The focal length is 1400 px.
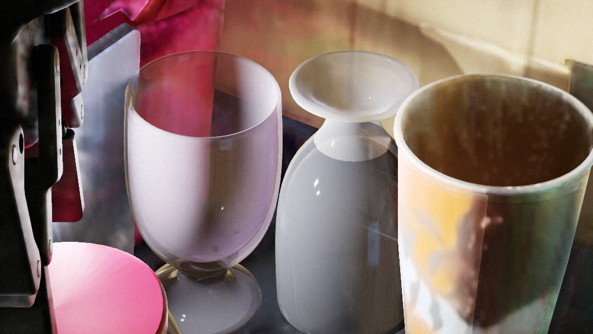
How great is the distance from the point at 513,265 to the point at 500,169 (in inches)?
2.82

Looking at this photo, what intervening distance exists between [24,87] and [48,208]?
43mm

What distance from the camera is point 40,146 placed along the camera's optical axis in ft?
1.40

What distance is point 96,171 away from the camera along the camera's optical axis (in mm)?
616

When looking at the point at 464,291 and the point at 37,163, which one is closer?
the point at 37,163

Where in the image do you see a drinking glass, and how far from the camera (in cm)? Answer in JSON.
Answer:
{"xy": [199, 144], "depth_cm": 57.4}

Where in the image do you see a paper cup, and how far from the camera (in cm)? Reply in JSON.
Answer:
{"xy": [507, 246], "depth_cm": 56.1}

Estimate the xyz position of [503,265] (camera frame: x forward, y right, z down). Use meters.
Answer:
(0.568, 0.084, 0.040)

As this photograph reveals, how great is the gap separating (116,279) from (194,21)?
17.7cm

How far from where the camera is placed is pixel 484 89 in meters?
0.61

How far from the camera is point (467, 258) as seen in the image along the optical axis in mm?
568

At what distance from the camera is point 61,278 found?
20.41 inches

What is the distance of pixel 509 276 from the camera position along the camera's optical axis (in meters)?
0.57

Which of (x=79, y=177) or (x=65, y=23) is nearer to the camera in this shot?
(x=65, y=23)

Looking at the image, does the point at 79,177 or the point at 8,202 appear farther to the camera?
the point at 79,177

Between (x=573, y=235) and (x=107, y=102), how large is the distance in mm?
205

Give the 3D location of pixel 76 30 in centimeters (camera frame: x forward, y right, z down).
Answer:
(49.8, -7.8, -4.8)

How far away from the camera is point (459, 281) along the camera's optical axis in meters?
0.58

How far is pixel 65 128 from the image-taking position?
1.632ft
